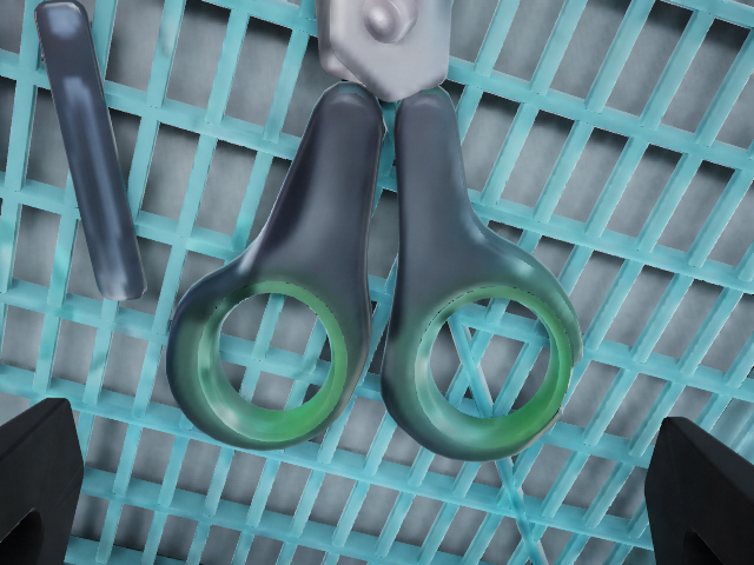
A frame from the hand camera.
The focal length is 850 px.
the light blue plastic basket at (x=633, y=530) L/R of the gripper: Right
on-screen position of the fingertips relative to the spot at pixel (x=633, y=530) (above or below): Above
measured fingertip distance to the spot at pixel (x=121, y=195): 0.050 m
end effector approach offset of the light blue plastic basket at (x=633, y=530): 0.021 m
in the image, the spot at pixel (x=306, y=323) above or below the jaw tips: Above
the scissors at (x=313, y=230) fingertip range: 0.030 m
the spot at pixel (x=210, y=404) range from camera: 0.135 m
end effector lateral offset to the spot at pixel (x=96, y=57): 0.036 m to the left
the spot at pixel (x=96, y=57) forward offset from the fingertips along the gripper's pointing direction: 0.026 m
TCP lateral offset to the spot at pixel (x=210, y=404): 0.025 m to the left
